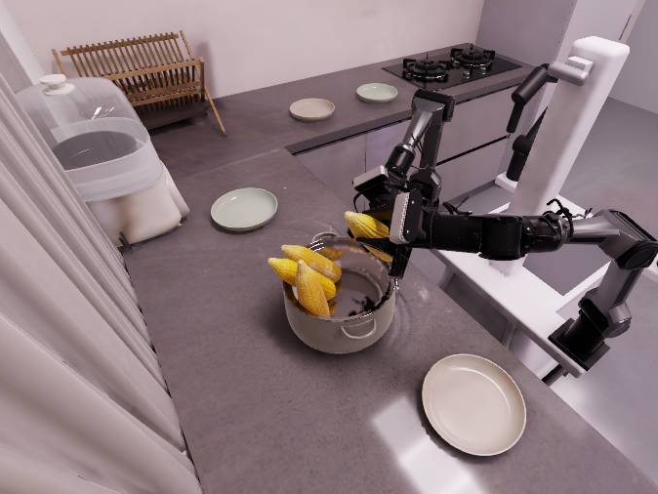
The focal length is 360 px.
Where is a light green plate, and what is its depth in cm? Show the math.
Location: (234, 211)
Endpoints: (211, 209), (276, 209)
Size in pixels = 276 − 211 = 65 px
Real size ≈ 19.3 cm
Distance from the camera = focal length × real size ÷ size in pixels = 360 × 19.3 ÷ 65 = 106.9 cm
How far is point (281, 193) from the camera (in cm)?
120.9
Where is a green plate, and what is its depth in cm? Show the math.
Location: (374, 94)
Endpoints: (357, 93), (397, 93)
Size in pixels = 397 − 357 = 40 px
Real size ≈ 19.5 cm
Distance from the camera = focal length × real size ÷ size in pixels = 360 × 19.5 ÷ 40 = 175.5 cm
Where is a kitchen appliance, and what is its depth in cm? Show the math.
Location: (113, 192)
Endpoints: (69, 177), (145, 128)
Size in pixels = √((145 − 69)² + (177 − 128)²) = 90 px
Real size ≈ 20.2 cm
Distance from the camera = focal length × real size ÷ size in pixels = 360 × 20.2 ÷ 90 = 80.8 cm
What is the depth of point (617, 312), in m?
0.763
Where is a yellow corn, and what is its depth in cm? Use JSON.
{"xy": [376, 230], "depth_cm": 63.1}
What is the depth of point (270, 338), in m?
0.823
